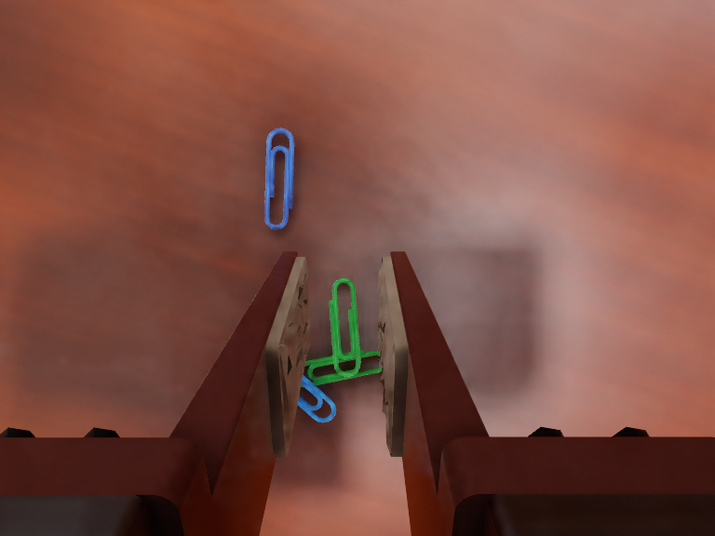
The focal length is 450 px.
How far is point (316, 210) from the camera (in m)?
0.129
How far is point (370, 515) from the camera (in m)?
0.137
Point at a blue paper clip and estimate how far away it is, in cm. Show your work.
Position in the image: (271, 165)
Opposite edges: (277, 229), (281, 128)
Apparent span = sqrt((281 - 277)**2 + (229 - 128)**2) = 101 px
Real span ~ 2.8 cm
Distance = focal length * real span / apparent span = 450 * 2.8 / 101 = 12.5 cm
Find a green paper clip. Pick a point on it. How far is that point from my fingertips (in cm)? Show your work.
Where the fingertips would meet: pixel (344, 298), depth ~ 10.8 cm
Green paper clip: pixel (336, 353), depth ~ 12.8 cm
Ahead = object depth - fingertip depth = 12.8 - 10.8 = 2.0 cm
Right of the fingertips ~ -0.3 cm
Down from the fingertips ~ 1.7 cm
Total distance = sqrt(ahead**2 + right**2 + down**2) = sqrt(2.0**2 + (-0.3)**2 + 1.7**2) = 2.6 cm
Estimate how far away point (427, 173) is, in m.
0.128
